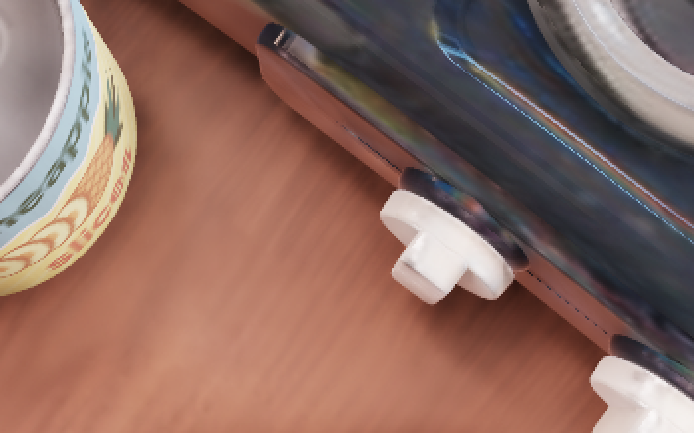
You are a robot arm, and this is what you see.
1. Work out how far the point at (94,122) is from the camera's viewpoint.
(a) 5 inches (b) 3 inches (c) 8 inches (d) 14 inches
(c) 8 inches
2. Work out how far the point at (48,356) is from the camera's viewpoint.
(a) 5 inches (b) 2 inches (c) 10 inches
(c) 10 inches
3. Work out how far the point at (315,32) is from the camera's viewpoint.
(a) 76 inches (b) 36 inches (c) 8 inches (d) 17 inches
(c) 8 inches
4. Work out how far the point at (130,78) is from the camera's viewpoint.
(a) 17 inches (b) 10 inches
(b) 10 inches
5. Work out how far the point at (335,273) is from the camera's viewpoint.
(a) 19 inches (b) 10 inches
(b) 10 inches
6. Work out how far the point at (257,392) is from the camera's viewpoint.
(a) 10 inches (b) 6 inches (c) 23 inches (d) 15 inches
(a) 10 inches
